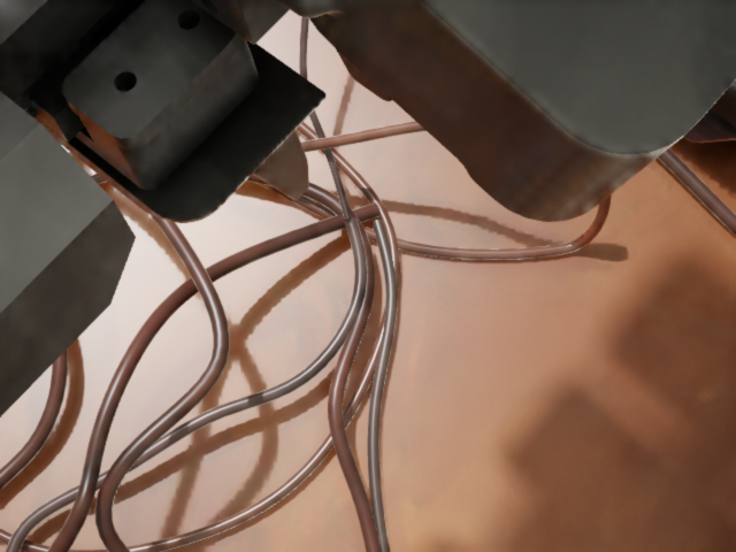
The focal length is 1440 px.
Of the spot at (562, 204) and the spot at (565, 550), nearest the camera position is the spot at (562, 204).
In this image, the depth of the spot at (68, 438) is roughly 15.2 in.
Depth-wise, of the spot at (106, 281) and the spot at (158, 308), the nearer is the spot at (106, 281).
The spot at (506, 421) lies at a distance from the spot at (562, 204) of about 9.1 in.
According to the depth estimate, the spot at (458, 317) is 15.7 in from the camera.
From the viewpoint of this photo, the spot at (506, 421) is 15.4 in away.
